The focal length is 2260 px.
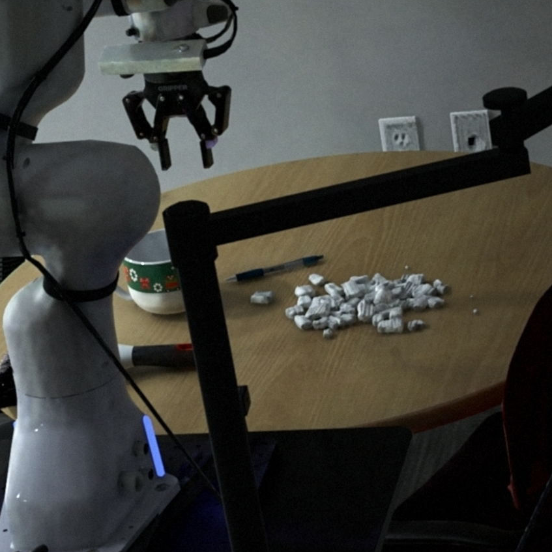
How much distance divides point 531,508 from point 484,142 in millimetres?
1356

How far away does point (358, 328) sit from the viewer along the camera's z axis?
114.59 inches

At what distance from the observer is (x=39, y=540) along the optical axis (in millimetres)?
2239

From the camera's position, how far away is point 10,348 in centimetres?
226.4

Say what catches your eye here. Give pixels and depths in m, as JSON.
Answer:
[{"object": "pen", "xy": [289, 264], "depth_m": 3.112}]

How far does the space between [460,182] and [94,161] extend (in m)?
0.452

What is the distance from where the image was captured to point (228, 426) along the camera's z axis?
1.892 m

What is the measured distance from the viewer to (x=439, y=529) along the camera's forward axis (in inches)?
103.48

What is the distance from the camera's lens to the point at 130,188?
216.4 cm

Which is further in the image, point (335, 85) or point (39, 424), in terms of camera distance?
point (335, 85)

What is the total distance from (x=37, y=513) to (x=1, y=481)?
0.251 meters

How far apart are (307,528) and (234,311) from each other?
2.466ft

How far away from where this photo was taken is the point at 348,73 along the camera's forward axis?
4.209 meters

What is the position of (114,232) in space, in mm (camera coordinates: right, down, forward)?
(-156, -41, 2177)

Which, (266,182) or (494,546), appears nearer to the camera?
(494,546)

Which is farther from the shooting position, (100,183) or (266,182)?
(266,182)

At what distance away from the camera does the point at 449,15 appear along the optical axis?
13.511ft

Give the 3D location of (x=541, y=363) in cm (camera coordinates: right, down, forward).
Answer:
(31.0, 10.3, 263.6)
